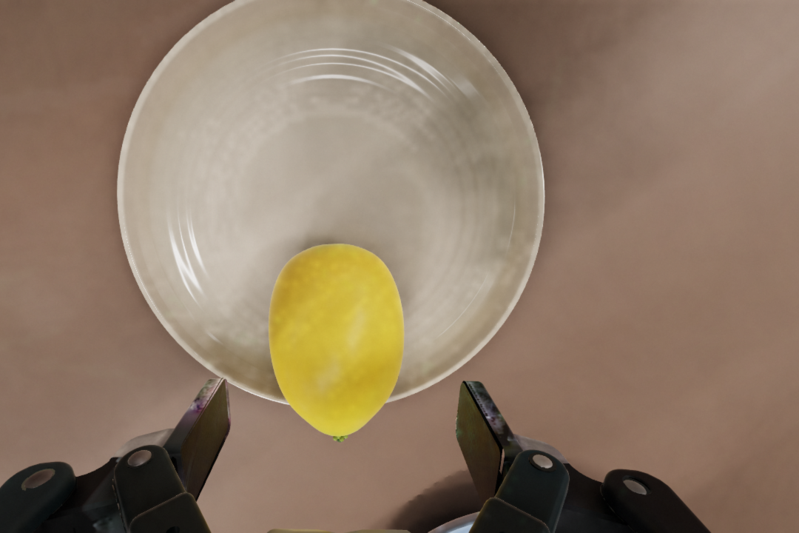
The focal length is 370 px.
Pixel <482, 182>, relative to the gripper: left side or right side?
Right
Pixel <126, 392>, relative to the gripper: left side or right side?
Left
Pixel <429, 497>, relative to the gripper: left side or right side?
Right
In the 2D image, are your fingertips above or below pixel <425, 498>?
Above
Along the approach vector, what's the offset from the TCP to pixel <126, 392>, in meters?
0.070 m
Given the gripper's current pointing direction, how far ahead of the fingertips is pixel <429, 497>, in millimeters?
71 mm
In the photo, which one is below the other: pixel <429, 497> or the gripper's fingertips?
Pixel <429, 497>
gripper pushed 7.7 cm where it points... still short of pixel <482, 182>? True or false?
False
